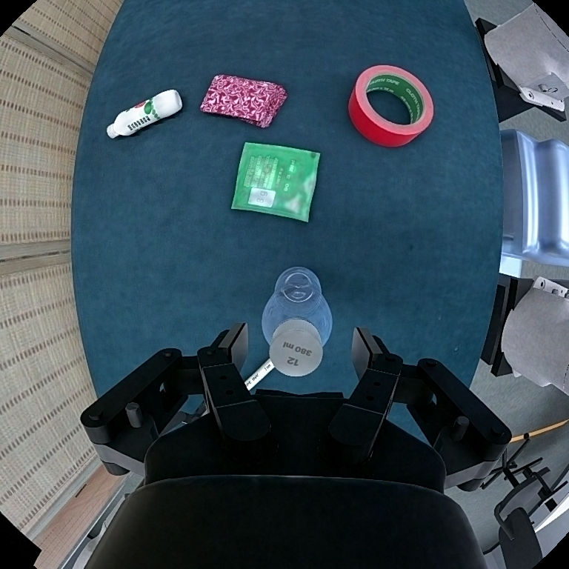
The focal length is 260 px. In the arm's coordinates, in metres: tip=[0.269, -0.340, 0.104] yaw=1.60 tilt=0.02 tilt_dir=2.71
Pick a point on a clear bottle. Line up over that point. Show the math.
Clear bottle: at (298, 281)
Spot straight below the gripper: (300, 283)
Offset right in the picture ≈ -0.001 m
Offset up in the picture ≈ 0.020 m
Picture right, in the arm's axes = (cos(yaw), sin(yaw)) = (cos(1.60), sin(1.60)) = (-0.029, 1.000)
Picture up, in the arm's axes = (-sin(yaw), cos(yaw)) = (-1.000, -0.029)
Move = offset right × picture right + offset up × picture up = -0.001 × (-0.029, 1.000) + 0.020 × (-1.000, -0.029) = (-0.020, -0.002) m
Goal = tip + move = (0.269, -0.340) + (-0.020, -0.002) = (0.249, -0.342) m
Distance to move = √((-0.020)² + (-0.002)²) = 0.02010 m
Lined up before moving (within 0.02 m)? 0.02010 ≥ 0.02, so no
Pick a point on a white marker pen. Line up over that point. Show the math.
White marker pen: at (254, 381)
Spot straight below the gripper: (300, 283)
Offset right in the picture ≈ -0.058 m
Offset up in the picture ≈ -0.139 m
Picture right, in the arm's axes = (cos(yaw), sin(yaw)) = (cos(1.60), sin(1.60)) = (-0.029, 1.000)
Picture up, in the arm's axes = (-sin(yaw), cos(yaw)) = (-1.000, -0.029)
Move = offset right × picture right + offset up × picture up = -0.058 × (-0.029, 1.000) + (-0.139) × (-1.000, -0.029) = (0.141, -0.054) m
Goal = tip + move = (0.269, -0.340) + (0.141, -0.054) = (0.410, -0.394) m
Distance to move = √(0.141² + (-0.054)²) = 0.151 m
Lined up before moving (within 0.02 m)? 0.151 ≥ 0.02, so no
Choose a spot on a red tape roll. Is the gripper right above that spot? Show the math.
Red tape roll: at (395, 85)
Spot straight below the gripper: (300, 283)
Offset right in the picture ≈ 0.120 m
Offset up in the picture ≈ 0.270 m
Picture right, in the arm's axes = (cos(yaw), sin(yaw)) = (cos(1.60), sin(1.60)) = (-0.029, 1.000)
Picture up, in the arm's axes = (-sin(yaw), cos(yaw)) = (-1.000, -0.029)
Move = offset right × picture right + offset up × picture up = 0.120 × (-0.029, 1.000) + 0.270 × (-1.000, -0.029) = (-0.273, 0.112) m
Goal = tip + move = (0.269, -0.340) + (-0.273, 0.112) = (-0.004, -0.228) m
Distance to move = √((-0.273)² + 0.112²) = 0.295 m
Lined up (within 0.02 m)? 0.295 ≥ 0.02, so no
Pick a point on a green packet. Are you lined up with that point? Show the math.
Green packet: at (257, 183)
Spot straight below the gripper: (300, 283)
Offset right in the picture ≈ -0.054 m
Offset up in the picture ≈ 0.123 m
Picture right, in the arm's axes = (cos(yaw), sin(yaw)) = (cos(1.60), sin(1.60)) = (-0.029, 1.000)
Picture up, in the arm's axes = (-sin(yaw), cos(yaw)) = (-1.000, -0.029)
Move = offset right × picture right + offset up × picture up = -0.054 × (-0.029, 1.000) + 0.123 × (-1.000, -0.029) = (-0.121, -0.058) m
Goal = tip + move = (0.269, -0.340) + (-0.121, -0.058) = (0.148, -0.398) m
Distance to move = √((-0.121)² + (-0.058)²) = 0.134 m
Lined up (within 0.02 m)? 0.134 ≥ 0.02, so no
